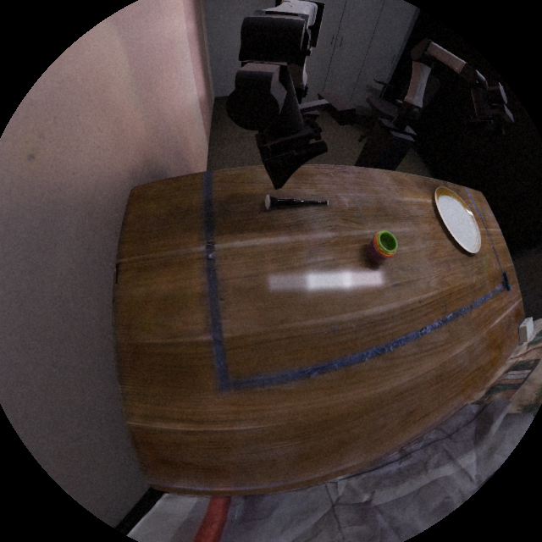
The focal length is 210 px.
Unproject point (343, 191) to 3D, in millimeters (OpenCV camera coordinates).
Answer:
(182, -199, 475)

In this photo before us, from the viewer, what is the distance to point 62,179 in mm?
194

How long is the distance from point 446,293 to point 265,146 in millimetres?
546

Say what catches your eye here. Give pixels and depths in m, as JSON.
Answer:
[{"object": "white plate", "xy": [458, 228], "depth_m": 0.486}, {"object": "makeup brush", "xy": [271, 203], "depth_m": 0.416}, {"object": "toy cup", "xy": [392, 245], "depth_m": 0.385}]

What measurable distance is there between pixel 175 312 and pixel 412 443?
606mm

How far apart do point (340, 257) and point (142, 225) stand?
17.49 inches

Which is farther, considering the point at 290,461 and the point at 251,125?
the point at 290,461

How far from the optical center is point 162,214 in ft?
1.370

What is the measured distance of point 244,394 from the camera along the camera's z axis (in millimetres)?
315

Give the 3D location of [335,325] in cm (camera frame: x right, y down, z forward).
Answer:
(12.1, 10.2, 36.7)

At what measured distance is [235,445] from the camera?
279 mm

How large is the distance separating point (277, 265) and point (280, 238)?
0.194 feet

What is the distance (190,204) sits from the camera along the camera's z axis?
16.94 inches

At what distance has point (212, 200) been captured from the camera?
0.437 m

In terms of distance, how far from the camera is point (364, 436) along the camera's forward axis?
0.961ft

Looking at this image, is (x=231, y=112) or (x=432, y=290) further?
(x=432, y=290)

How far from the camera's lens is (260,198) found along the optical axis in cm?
44.6

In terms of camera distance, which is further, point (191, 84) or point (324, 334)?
point (191, 84)
